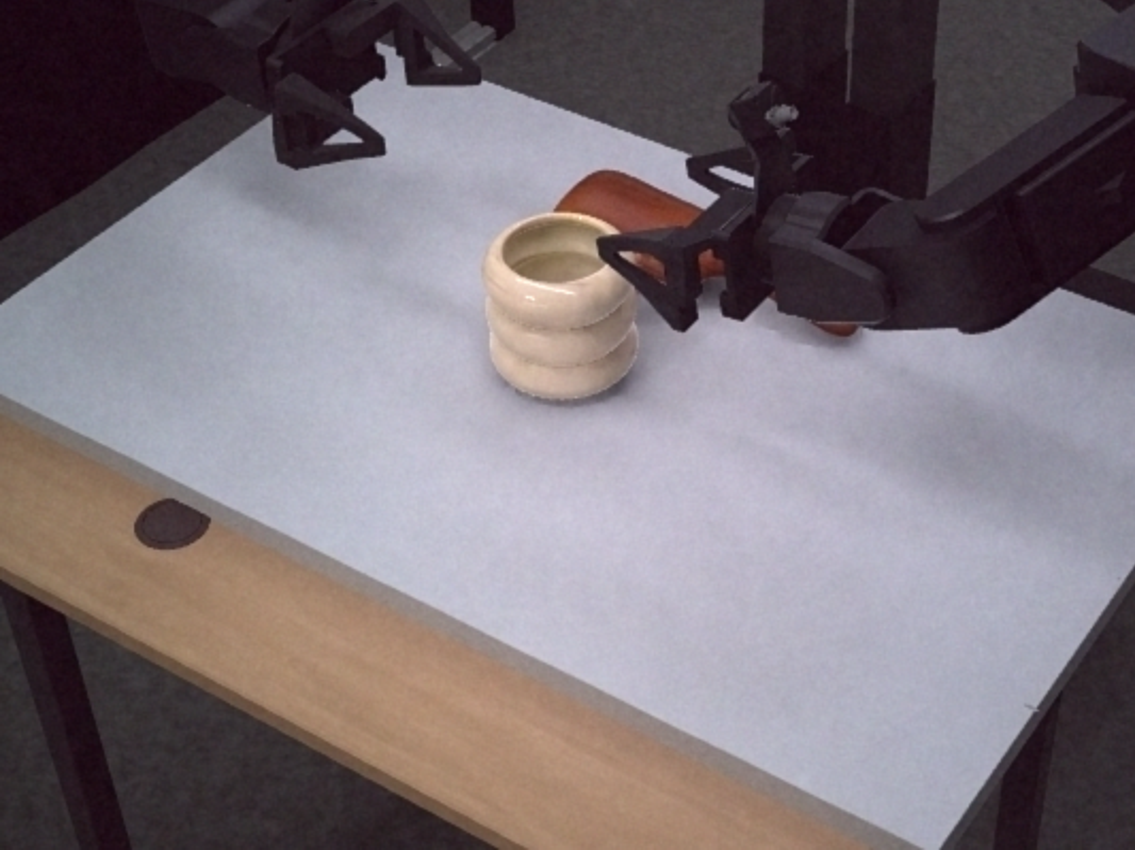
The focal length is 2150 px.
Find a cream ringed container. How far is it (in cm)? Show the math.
Position in the image: (563, 290)
Opposite edges: (550, 213), (571, 398)
Span in pixels = √((571 − 550)² + (398 − 213)²) = 186 px
Physical span ≈ 12.8 cm
Depth = focal length × physical span ÷ span in pixels = 2150 × 12.8 ÷ 186 = 148.0 cm
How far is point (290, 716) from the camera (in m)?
1.29
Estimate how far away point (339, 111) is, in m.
1.42
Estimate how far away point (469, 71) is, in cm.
148.6
